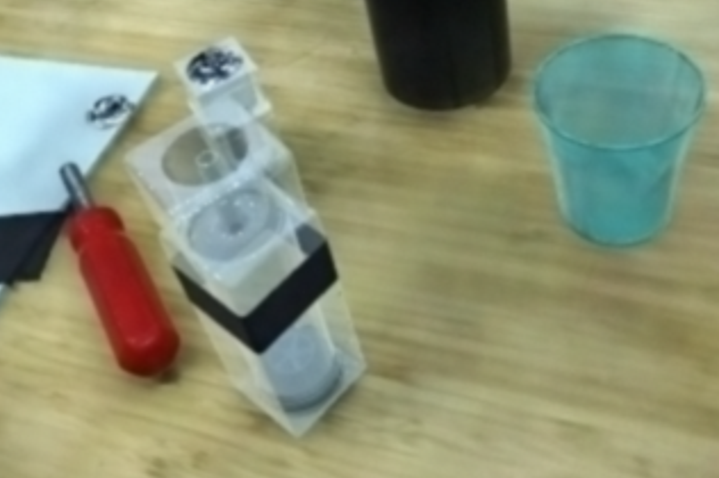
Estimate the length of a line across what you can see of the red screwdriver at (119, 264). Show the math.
True span ≈ 2.9 cm
Endpoints: (84, 282), (140, 255)
Span in pixels = sqrt((140 - 84)^2 + (282 - 255)^2) = 62 px
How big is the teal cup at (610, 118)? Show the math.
True span ≈ 10.2 cm
Endpoints: (576, 234), (636, 34)
Span in pixels = sqrt((636 - 576)^2 + (234 - 34)^2) = 209 px
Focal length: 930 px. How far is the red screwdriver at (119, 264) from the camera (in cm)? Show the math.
Distance from the camera = focal length * true span / span in pixels = 930 * 2.9 / 62 = 43.5 cm
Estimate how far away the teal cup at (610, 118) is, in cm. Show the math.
Distance from the camera = focal length * true span / span in pixels = 930 * 10.2 / 209 = 45.4 cm
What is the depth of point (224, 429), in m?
0.414
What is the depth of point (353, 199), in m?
0.506
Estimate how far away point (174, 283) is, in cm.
47.9
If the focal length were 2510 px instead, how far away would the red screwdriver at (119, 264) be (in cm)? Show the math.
Distance from the camera = focal length * true span / span in pixels = 2510 * 2.9 / 62 = 117.4 cm
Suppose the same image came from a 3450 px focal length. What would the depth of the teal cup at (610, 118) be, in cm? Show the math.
Distance from the camera = focal length * true span / span in pixels = 3450 * 10.2 / 209 = 168.4 cm
